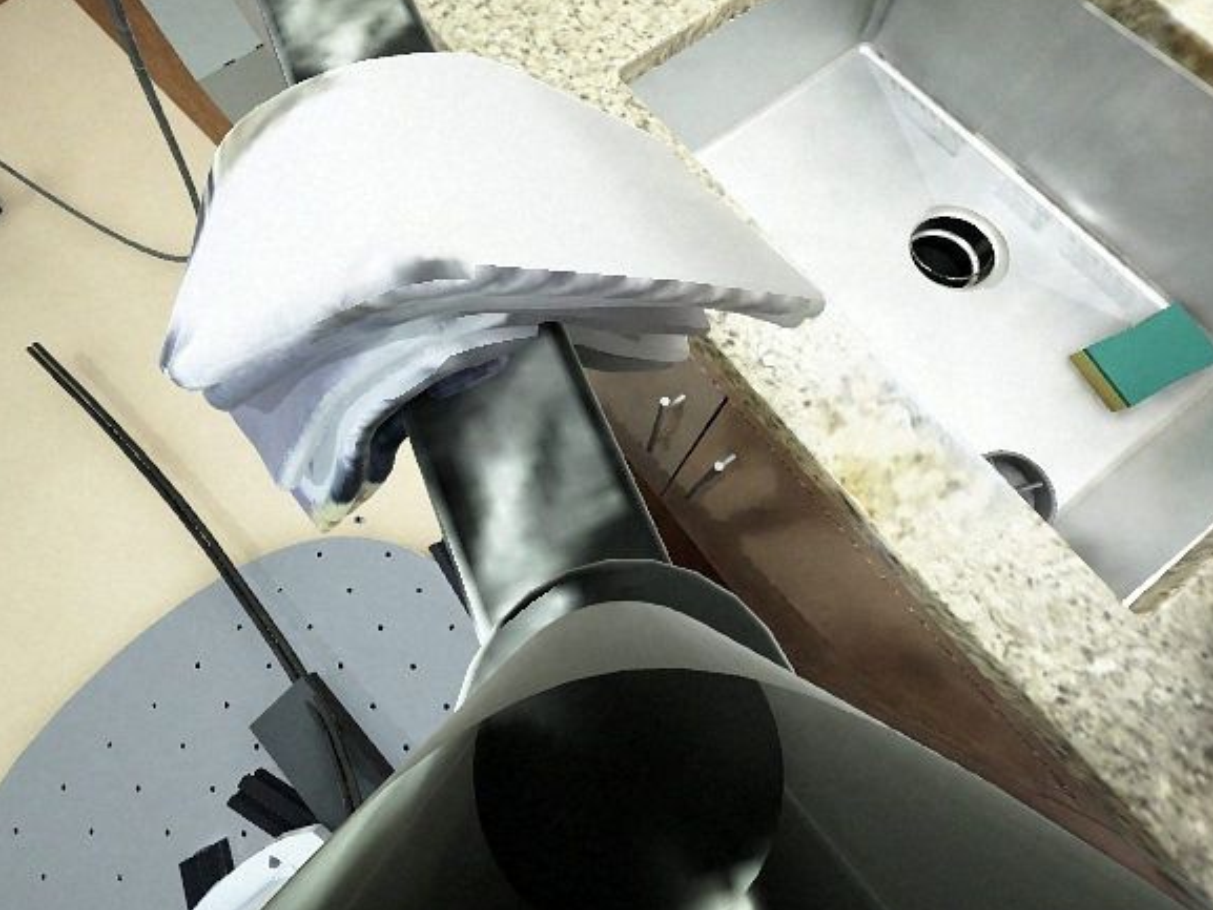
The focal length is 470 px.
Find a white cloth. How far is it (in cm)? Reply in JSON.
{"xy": [469, 192], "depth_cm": 4.9}
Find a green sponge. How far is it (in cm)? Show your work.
Position in the image: (1142, 360)
Edge pixels: (1091, 385), (1202, 330)
Apparent size = sqrt((1202 - 1091)^2 + (385 - 330)^2) = 124 px
True size ≈ 11.5 cm
Distance from the camera = focal length * true size / apparent size = 470 * 11.5 / 124 = 43.6 cm
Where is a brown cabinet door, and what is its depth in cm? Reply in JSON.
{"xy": [869, 623], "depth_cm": 48.3}
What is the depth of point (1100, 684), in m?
0.277
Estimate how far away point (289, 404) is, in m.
0.062
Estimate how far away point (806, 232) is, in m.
0.522
